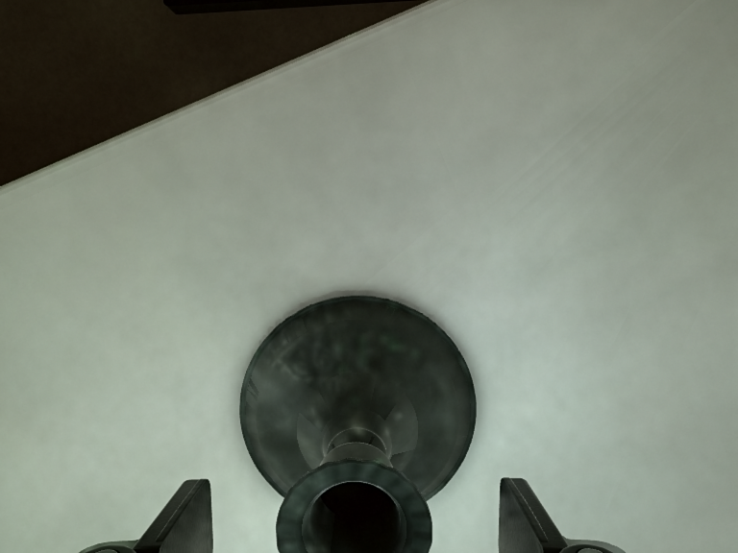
Prompt: Now determine: the spot at 30,95 or the spot at 554,23, which is farther from the camera?
Response: The spot at 30,95.

Prompt: Now determine: the spot at 695,140 or the dark grey flared cone at pixel 381,447, which is farther from the camera?
Response: The spot at 695,140.

Prompt: Now determine: the spot at 723,90 or the spot at 216,86, which is farther from the camera?
Response: The spot at 216,86.

Prompt: For the log: distance between the dark grey flared cone at pixel 381,447 and the spot at 695,140? Answer in centimeters.
Response: Approximately 16.4 centimeters.

Prompt: How far is the spot at 554,23 from the spot at 30,95? Answer in centimeters.
Response: Approximately 109.5 centimeters.

Prompt: At what distance from the camera does the spot at 259,281 appear? Answer in centimeters.
Response: Approximately 23.3 centimeters.

